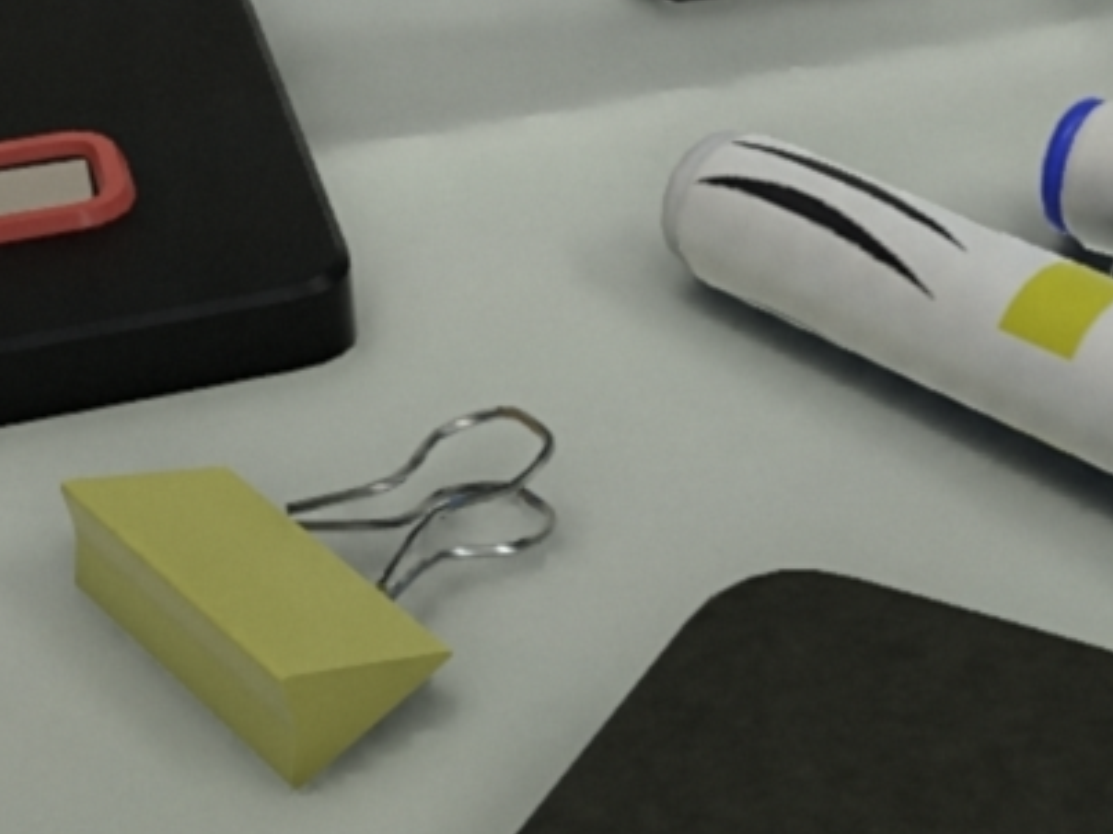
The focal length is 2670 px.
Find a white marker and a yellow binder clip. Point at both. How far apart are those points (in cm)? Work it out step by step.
White marker: at (1042, 363), depth ≈ 26.5 cm
Yellow binder clip: at (200, 545), depth ≈ 24.3 cm
Offset in the image plane ≈ 7.9 cm
Depth offset = 26.5 - 24.3 = 2.2 cm
Total distance = sqrt(offset in the image plane^2 + depth offset^2) = sqrt(7.9^2 + 2.2^2) = 8.2 cm
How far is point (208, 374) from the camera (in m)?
0.284
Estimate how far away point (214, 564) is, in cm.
24.1
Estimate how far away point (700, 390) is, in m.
0.286
